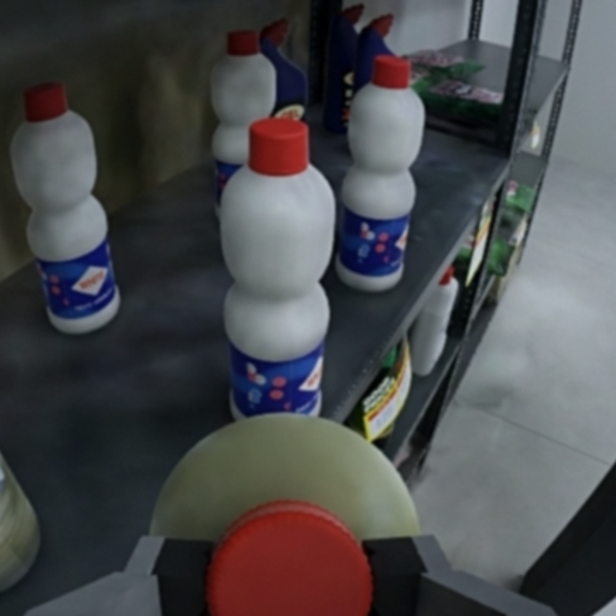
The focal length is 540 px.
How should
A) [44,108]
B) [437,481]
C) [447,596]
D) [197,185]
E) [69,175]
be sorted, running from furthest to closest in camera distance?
[437,481], [197,185], [69,175], [44,108], [447,596]

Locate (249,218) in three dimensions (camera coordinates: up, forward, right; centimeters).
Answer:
(4.5, 26.8, -2.9)

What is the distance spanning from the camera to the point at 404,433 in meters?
0.869

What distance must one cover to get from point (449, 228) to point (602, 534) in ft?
1.932

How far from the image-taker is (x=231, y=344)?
1.110 ft

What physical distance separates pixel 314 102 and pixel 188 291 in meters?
0.616

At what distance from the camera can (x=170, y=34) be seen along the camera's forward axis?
23.94 inches

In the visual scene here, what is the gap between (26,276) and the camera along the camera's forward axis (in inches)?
20.41

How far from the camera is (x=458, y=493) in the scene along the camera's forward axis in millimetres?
1320

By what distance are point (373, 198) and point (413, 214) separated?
20.8cm

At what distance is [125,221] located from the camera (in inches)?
23.98

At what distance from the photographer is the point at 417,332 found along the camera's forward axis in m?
0.911

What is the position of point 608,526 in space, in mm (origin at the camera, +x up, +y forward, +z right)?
(-352, 748, 497)

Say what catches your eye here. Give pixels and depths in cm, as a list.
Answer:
- white bottle [269, 279]: 28.6 cm

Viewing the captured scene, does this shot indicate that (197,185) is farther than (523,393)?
No

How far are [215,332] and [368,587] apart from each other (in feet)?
1.284

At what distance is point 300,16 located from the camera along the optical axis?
0.837 m

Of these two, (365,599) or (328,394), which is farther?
(328,394)
